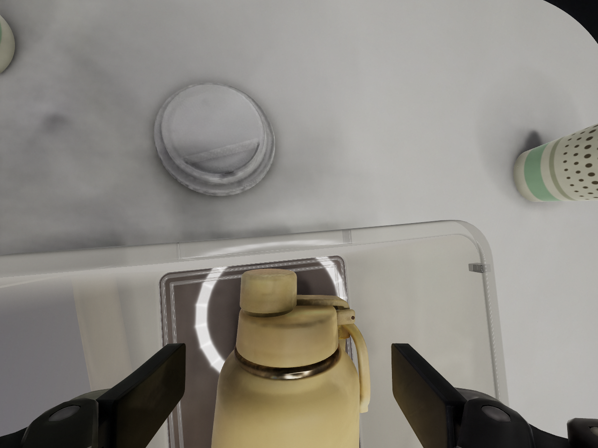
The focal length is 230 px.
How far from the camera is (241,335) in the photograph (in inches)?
5.25

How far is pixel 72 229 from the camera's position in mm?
168

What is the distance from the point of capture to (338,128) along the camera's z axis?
21.8cm

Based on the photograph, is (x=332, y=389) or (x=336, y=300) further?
(x=336, y=300)

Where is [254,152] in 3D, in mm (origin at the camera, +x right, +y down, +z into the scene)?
(-35, -57, 184)

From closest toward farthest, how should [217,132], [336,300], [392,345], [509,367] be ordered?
[392,345]
[336,300]
[217,132]
[509,367]

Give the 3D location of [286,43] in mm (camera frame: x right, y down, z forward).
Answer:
(-11, -164, 211)

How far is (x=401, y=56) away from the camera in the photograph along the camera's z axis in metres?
0.24

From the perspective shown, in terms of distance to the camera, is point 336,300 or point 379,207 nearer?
point 336,300

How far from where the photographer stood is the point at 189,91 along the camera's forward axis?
0.565ft

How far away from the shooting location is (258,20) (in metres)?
0.21

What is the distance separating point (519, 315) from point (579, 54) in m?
0.34

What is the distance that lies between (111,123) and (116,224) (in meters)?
0.08

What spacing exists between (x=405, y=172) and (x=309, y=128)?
106 millimetres

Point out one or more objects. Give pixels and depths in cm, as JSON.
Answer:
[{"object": "white cup lid", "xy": [217, 143], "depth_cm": 17.5}]

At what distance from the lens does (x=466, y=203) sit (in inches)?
9.71

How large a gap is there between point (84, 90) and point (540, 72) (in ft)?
1.54

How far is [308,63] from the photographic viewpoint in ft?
0.70
